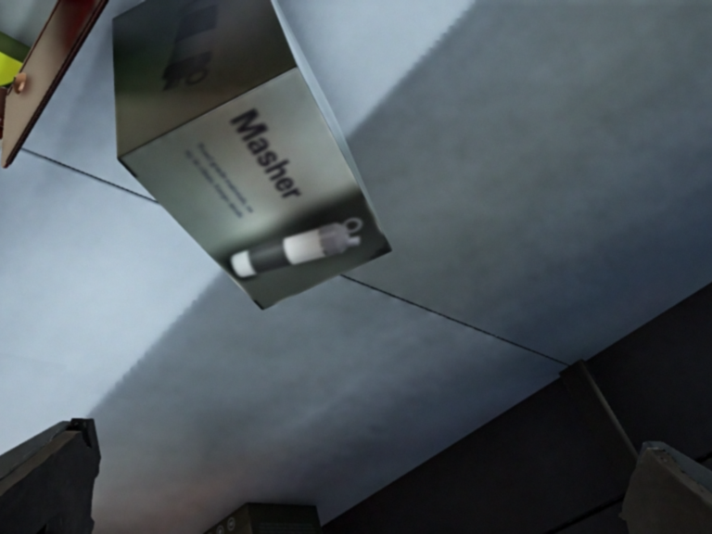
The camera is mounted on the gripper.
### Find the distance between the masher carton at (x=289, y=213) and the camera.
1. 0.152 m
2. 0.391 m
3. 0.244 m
3

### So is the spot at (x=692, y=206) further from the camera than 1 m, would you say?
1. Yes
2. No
2

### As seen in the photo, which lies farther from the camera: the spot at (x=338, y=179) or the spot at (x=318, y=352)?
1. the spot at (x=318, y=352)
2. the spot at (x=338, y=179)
1

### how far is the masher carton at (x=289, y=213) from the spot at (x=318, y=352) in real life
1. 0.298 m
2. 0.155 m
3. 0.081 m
1

